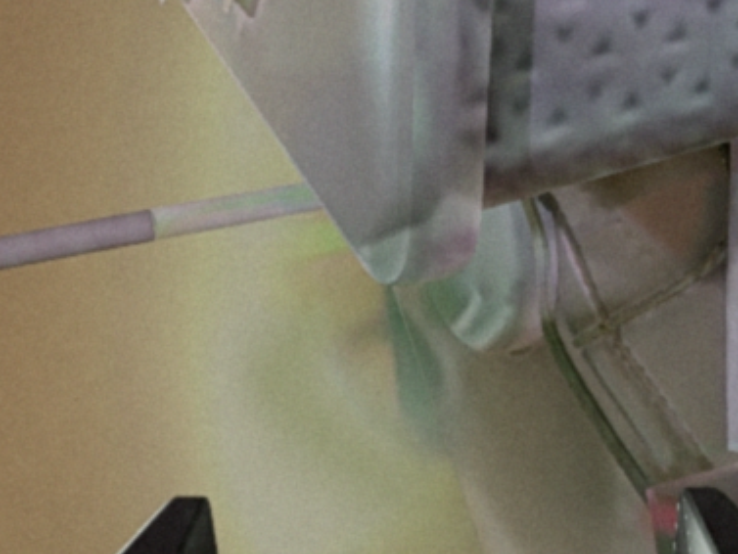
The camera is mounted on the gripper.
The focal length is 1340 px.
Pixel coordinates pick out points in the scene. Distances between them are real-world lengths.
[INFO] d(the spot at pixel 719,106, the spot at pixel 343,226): 0.065 m
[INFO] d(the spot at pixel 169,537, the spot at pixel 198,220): 0.274 m
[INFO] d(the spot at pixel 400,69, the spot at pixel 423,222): 0.024 m
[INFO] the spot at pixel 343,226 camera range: 0.224 m
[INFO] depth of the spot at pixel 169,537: 0.098 m
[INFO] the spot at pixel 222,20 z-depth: 0.279 m
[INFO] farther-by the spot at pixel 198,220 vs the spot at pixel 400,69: 0.184 m
